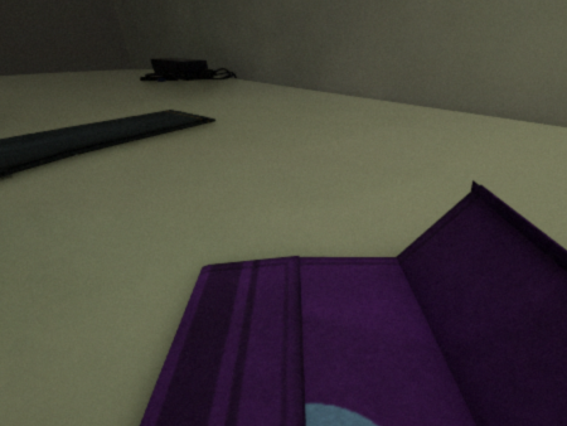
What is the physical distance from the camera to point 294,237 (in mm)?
217

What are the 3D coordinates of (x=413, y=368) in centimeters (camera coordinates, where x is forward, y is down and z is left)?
(10.2, 6.4, -5.3)

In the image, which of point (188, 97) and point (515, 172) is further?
point (188, 97)

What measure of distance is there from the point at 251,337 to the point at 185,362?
0.098 ft

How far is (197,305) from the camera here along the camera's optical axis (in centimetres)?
14.3

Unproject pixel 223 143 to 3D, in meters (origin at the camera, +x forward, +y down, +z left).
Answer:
(0.450, -0.092, 0.087)

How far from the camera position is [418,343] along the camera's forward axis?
4.43 inches

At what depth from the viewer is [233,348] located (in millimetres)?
115

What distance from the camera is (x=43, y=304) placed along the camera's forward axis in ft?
0.53

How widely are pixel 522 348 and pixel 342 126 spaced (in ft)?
1.57

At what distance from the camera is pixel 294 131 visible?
0.50 meters

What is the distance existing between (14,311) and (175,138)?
36.3cm

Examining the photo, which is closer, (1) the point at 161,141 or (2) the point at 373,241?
(2) the point at 373,241

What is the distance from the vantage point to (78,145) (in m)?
0.41

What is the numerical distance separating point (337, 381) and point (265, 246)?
0.396 feet

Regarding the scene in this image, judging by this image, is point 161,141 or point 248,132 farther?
point 248,132

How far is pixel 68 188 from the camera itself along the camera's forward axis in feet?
1.02
